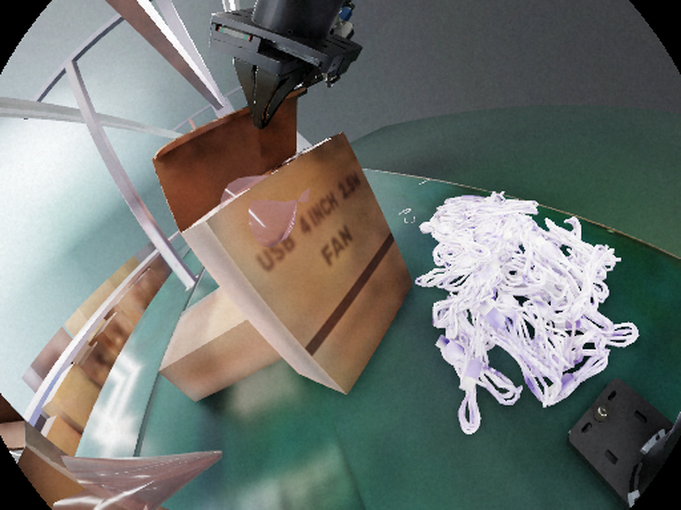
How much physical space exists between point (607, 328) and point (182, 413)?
0.60 metres

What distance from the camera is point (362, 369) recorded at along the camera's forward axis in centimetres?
29.1

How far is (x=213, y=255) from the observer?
0.685 feet

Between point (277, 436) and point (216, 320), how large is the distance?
20.5 centimetres

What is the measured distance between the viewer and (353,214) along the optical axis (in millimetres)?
285

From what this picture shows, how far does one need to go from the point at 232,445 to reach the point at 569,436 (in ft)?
1.21

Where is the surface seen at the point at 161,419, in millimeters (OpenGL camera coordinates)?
(-343, -315, -359)

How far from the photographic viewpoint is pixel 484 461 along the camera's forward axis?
14.5 cm

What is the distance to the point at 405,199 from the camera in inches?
25.73

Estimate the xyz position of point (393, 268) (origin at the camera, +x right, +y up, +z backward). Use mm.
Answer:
(68, -18, -340)

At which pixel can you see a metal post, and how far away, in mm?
(87,116), 604 mm

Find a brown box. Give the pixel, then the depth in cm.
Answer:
[358,258], 28.8 cm

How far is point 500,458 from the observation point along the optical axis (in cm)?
13.9

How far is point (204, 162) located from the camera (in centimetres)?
21.7

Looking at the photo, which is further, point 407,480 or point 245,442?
point 245,442

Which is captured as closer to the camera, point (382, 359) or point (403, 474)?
point (403, 474)

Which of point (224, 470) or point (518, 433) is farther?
point (224, 470)

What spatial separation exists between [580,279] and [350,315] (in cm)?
24.6

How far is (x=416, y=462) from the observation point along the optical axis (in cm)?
17.3
